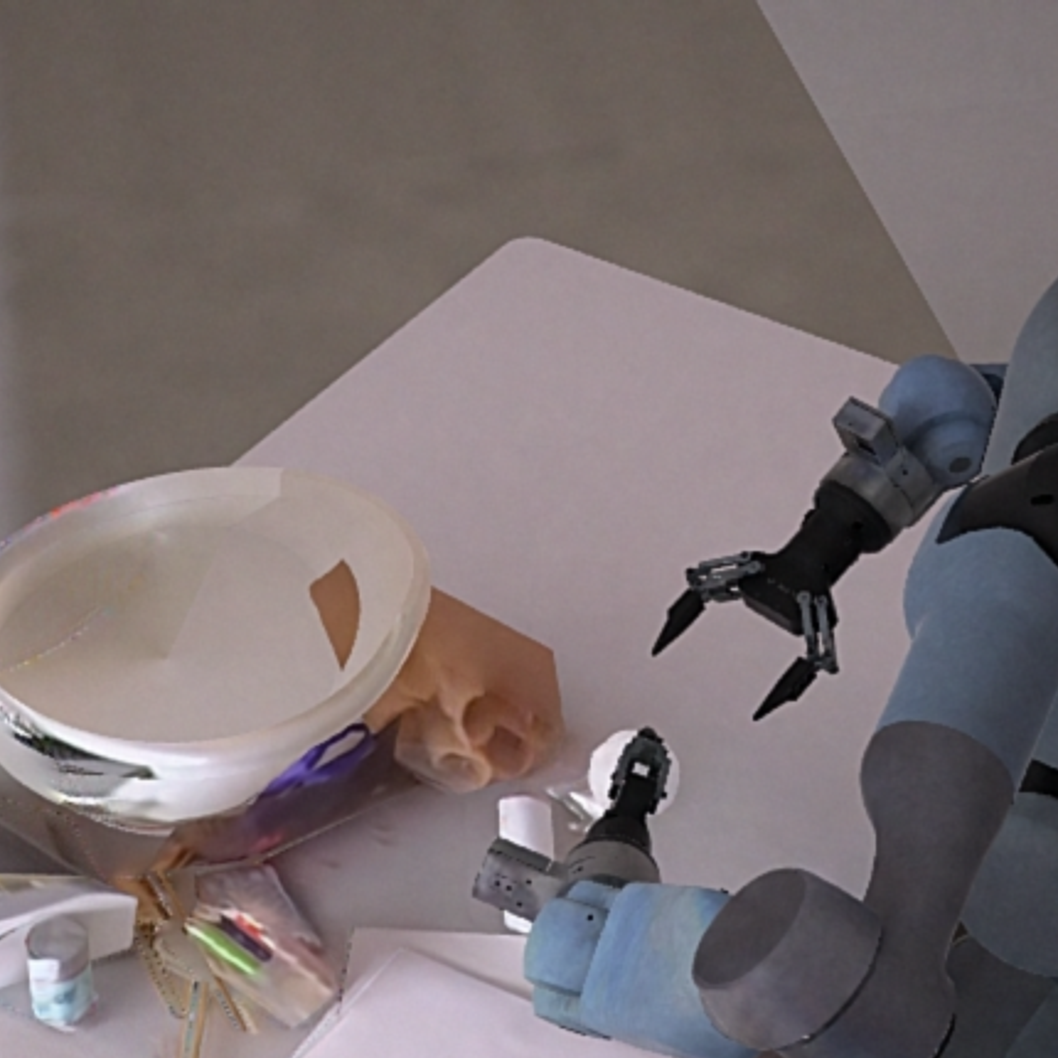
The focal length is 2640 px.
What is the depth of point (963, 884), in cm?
142.3
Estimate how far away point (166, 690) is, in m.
2.191
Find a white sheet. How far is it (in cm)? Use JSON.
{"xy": [471, 950], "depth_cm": 204.2}
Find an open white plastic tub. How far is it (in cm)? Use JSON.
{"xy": [136, 636], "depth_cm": 224.6}
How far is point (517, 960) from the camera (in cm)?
203.4
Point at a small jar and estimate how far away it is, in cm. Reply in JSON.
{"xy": [52, 938], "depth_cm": 195.4}
